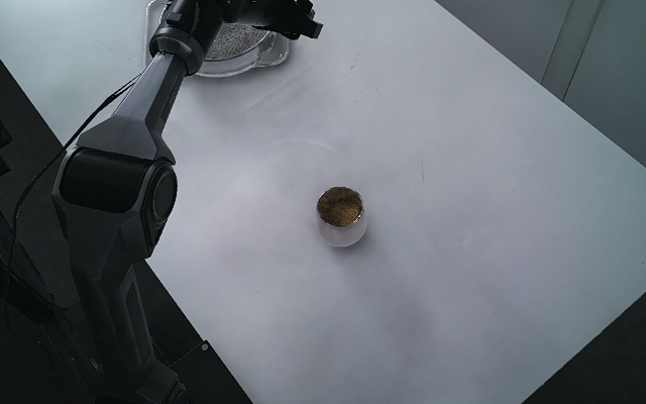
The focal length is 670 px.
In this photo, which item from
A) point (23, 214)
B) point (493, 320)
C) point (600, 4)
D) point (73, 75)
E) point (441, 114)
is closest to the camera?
point (493, 320)

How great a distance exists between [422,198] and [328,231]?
0.581 ft

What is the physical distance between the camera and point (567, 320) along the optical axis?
36.67 inches

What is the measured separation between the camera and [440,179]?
3.458 feet

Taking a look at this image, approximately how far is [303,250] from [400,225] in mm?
152

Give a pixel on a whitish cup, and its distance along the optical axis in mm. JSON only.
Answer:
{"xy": [337, 238], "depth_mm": 959}

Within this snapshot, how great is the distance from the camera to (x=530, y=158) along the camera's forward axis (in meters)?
1.06

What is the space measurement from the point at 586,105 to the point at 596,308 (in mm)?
944

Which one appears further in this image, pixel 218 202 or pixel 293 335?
pixel 218 202

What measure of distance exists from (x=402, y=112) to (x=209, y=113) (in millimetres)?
327

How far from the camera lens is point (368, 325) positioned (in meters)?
0.94

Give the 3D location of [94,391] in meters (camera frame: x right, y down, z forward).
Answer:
(-0.252, 0.209, 0.737)

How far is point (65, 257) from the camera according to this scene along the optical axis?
1.86 meters

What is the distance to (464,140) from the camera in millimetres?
1087

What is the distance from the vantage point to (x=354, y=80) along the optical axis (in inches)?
45.68

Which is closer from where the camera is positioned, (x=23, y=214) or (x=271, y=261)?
(x=271, y=261)

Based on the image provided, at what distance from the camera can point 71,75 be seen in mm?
1201

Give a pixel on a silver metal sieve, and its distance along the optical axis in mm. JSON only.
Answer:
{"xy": [262, 51], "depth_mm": 1159}

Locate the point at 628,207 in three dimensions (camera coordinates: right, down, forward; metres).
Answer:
(0.462, 0.008, 1.012)
